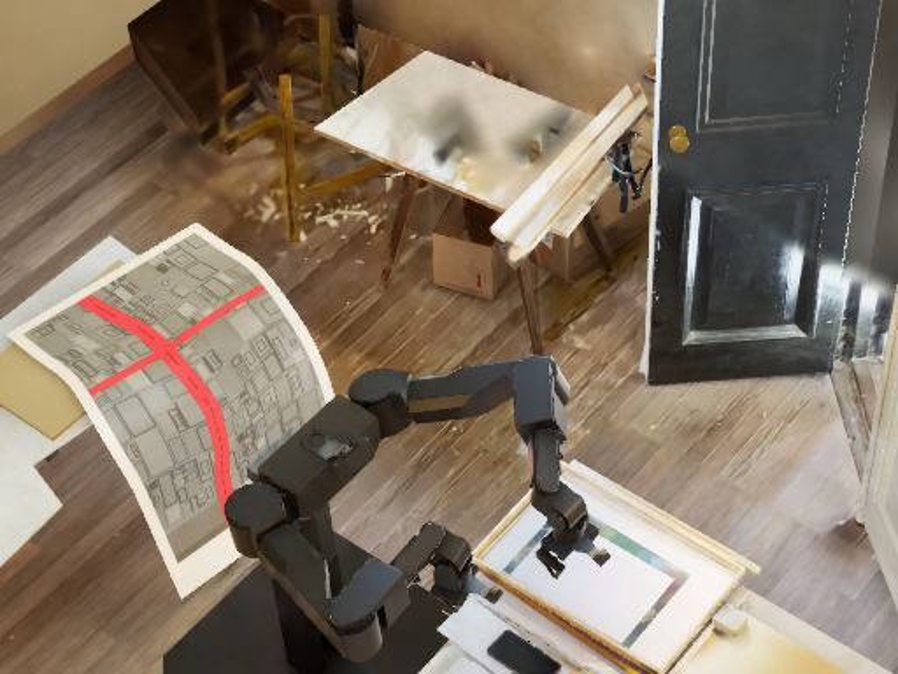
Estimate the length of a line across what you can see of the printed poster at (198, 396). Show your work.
Real size ≈ 60.4 cm
Endpoints: (112, 454), (305, 326)
Size in pixels = √((305 − 112)² + (454 − 326)²) = 232 px
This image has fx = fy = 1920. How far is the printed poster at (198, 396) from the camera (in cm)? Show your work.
Depth = focal length × real size / size in pixels = 1920 × 60.4 / 232 = 499.9 cm
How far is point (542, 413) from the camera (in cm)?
391.8
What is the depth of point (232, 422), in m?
4.880
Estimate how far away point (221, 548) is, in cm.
510.4
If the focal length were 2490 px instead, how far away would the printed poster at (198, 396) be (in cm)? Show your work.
Depth = focal length × real size / size in pixels = 2490 × 60.4 / 232 = 648.3 cm
